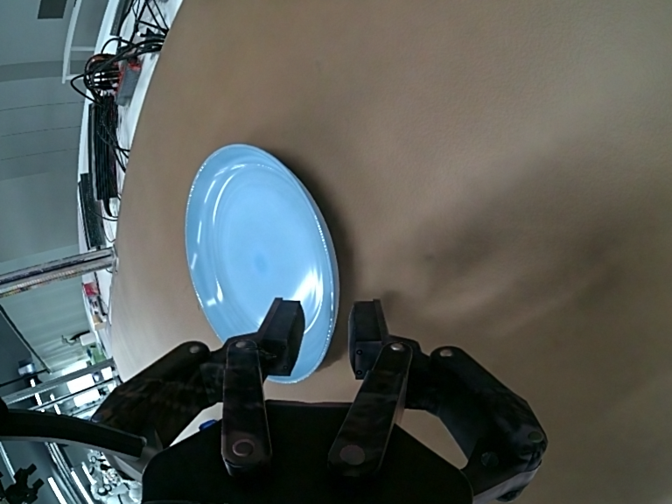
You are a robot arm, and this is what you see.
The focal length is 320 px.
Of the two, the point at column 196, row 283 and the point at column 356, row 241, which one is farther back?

point at column 196, row 283

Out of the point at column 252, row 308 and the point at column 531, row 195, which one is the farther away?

point at column 252, row 308

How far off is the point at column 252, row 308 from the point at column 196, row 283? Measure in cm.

7.3

